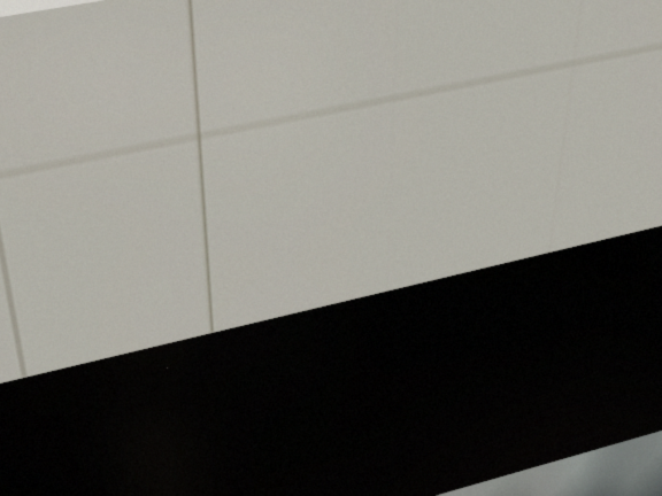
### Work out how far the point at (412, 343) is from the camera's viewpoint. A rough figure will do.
270 cm

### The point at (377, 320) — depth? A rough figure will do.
263 cm

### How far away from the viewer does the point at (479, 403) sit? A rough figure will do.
288 cm

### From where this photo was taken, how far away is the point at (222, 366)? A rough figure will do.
256 cm

